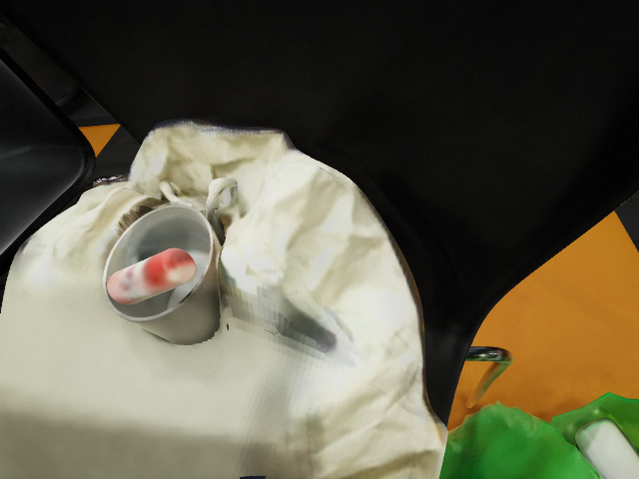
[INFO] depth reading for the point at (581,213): 0.142 metres.
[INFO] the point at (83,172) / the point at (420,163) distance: 0.561 metres.
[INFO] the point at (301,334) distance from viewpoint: 0.219 metres.
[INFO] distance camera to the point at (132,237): 0.288 metres.
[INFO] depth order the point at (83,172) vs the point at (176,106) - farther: The point at (83,172).
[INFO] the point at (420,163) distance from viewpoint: 0.204 metres.
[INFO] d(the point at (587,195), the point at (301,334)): 0.167 metres.
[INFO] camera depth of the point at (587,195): 0.135 metres.
